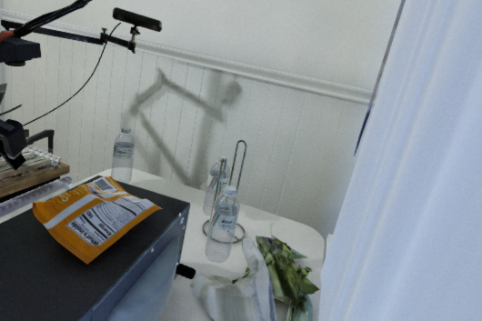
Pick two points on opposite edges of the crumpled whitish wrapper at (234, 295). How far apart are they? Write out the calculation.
Actual size ≈ 14.8 cm
Endpoints: (208, 313), (269, 272)
Size in pixels = √((269 - 208)² + (313 - 272)²) = 73 px
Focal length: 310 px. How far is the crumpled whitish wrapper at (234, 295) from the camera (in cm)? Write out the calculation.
Distance = focal length · actual size / size in pixels = 310 · 14.8 / 73 = 62.8 cm
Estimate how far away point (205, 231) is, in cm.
87.5
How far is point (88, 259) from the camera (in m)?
0.40
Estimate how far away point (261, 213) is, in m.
1.04
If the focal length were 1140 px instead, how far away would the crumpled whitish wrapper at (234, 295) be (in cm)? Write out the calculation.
Distance = focal length · actual size / size in pixels = 1140 · 14.8 / 73 = 231.1 cm
